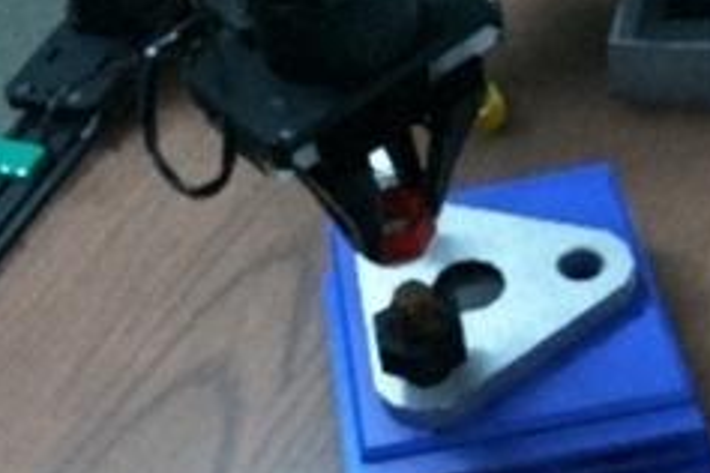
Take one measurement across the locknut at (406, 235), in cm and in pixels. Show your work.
Physical size ≈ 3.0 cm
Edge pixels: (404, 265), (410, 192)
Size in pixels = sqrt((410 - 404)^2 + (265 - 192)^2) = 73 px
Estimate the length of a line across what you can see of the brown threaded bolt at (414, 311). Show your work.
Physical size ≈ 2.8 cm
Edge pixels: (409, 279), (420, 344)
Size in pixels = sqrt((420 - 409)^2 + (344 - 279)^2) = 66 px
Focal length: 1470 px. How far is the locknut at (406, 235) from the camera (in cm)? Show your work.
Distance = focal length * physical size / size in pixels = 1470 * 3.0 / 73 = 60.4 cm
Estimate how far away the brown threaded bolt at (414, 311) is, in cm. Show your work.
Distance = focal length * physical size / size in pixels = 1470 * 2.8 / 66 = 62.4 cm
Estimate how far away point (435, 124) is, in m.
0.540
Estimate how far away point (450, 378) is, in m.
0.637
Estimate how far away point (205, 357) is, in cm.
77.4
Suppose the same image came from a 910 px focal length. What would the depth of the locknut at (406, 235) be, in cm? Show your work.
Distance = focal length * physical size / size in pixels = 910 * 3.0 / 73 = 37.4 cm
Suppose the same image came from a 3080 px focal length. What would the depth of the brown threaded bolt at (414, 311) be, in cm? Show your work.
Distance = focal length * physical size / size in pixels = 3080 * 2.8 / 66 = 130.7 cm
